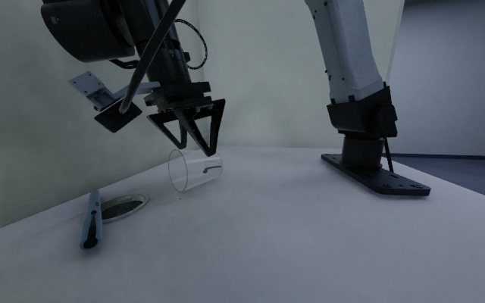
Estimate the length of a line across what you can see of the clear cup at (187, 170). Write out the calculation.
Actual size ≈ 9.8 cm
Edge pixels: (168, 170), (222, 170)
Size in the image = 222 - 168 = 54 px
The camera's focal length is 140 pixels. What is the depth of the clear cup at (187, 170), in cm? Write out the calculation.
Depth = focal length · actual size / size in the image = 140 · 9.8 / 54 = 25.4 cm
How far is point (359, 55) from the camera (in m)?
0.22
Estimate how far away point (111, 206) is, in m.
0.21
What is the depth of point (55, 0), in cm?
15.4
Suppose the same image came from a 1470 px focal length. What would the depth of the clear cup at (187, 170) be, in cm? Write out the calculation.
Depth = focal length · actual size / size in the image = 1470 · 9.8 / 54 = 266.8 cm
